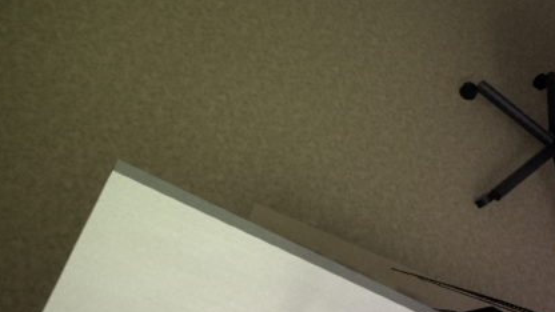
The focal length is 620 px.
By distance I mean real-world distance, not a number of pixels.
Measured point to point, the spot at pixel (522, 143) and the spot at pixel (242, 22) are 101 cm apart.
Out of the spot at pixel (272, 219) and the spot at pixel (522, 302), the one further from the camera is the spot at pixel (522, 302).
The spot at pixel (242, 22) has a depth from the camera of 170 cm.
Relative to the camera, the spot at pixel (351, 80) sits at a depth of 180 cm.
